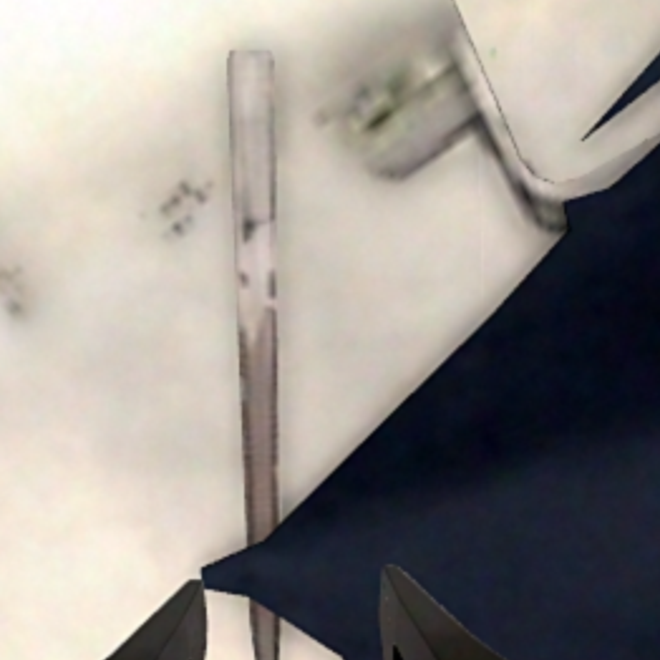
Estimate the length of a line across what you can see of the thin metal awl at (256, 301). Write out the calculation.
Real size ≈ 14.0 cm
Endpoints: (250, 50), (262, 541)
Size in pixels = √((262 - 250)² + (541 - 50)²) = 491 px
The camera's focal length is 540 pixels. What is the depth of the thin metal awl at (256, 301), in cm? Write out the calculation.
Distance from the camera = focal length · real size / size in pixels = 540 · 14.0 / 491 = 15.4 cm
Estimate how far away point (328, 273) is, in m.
0.150
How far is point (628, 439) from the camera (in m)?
0.152
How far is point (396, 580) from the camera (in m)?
0.096
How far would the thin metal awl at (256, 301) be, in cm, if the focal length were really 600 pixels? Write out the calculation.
Distance from the camera = focal length · real size / size in pixels = 600 · 14.0 / 491 = 17.1 cm
